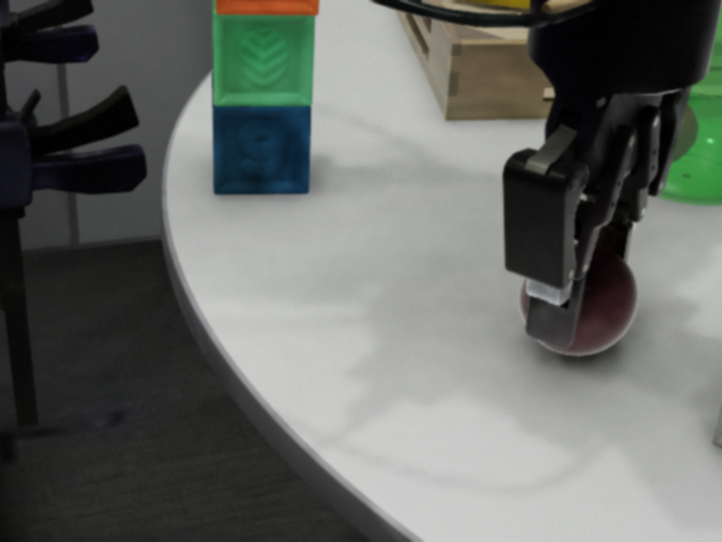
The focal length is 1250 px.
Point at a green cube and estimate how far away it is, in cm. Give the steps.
Location: (257, 59)
Edges: (213, 53), (314, 53)
Size in the image = 314 − 213 = 101 px
Actual size ≈ 5.4 cm
Distance = focal length × actual size / size in the image = 1250 × 5.4 / 101 = 66.8 cm
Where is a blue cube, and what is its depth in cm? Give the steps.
Location: (275, 136)
Edges: (213, 132), (310, 132)
Size in the image = 310 − 213 = 97 px
Actual size ≈ 5.4 cm
Distance = focal length × actual size / size in the image = 1250 × 5.4 / 97 = 69.6 cm
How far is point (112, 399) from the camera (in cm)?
175.3
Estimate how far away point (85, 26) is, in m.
1.037
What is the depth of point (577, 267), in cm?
52.8
